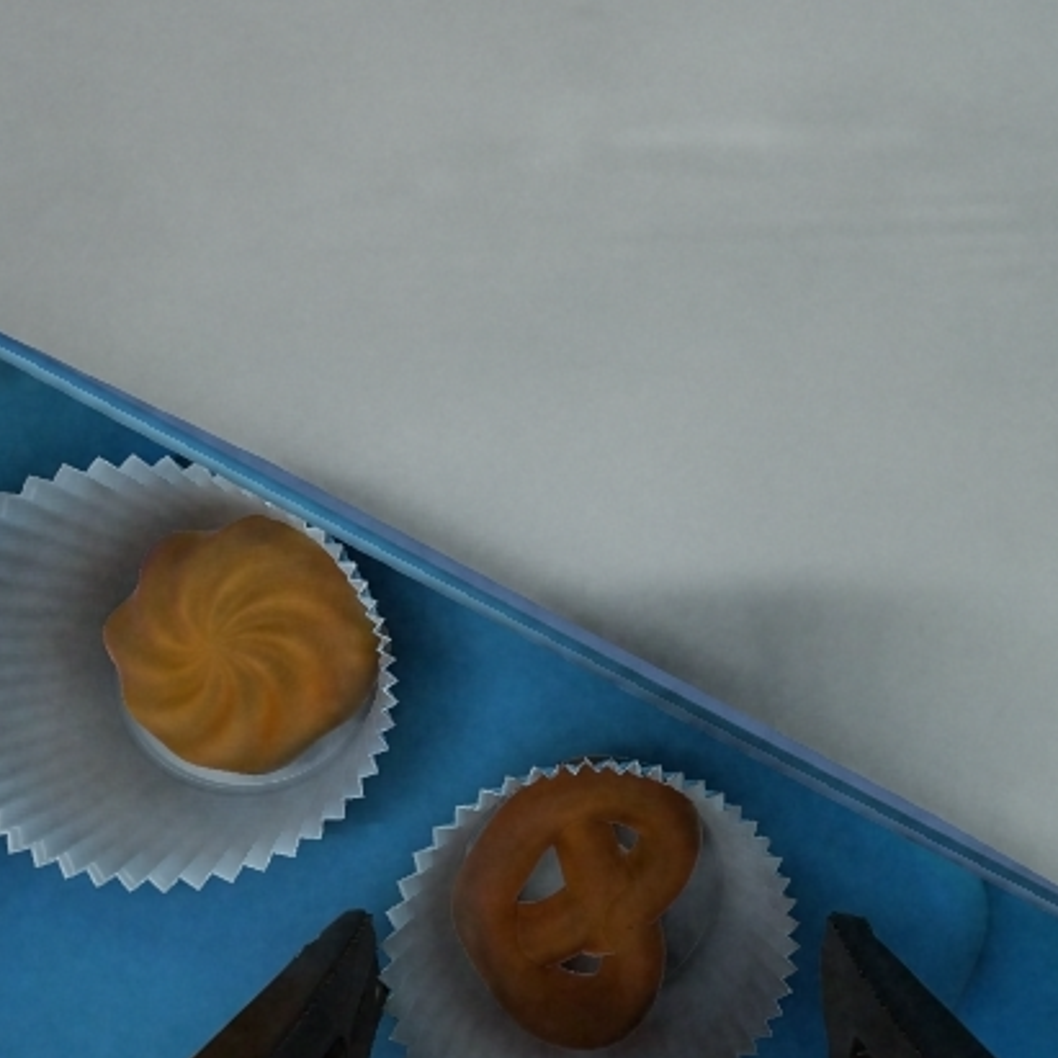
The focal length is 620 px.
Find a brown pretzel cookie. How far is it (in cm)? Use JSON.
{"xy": [547, 933], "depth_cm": 10.4}
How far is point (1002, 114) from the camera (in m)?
0.130
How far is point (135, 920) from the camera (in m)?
0.110
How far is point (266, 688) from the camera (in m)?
0.099
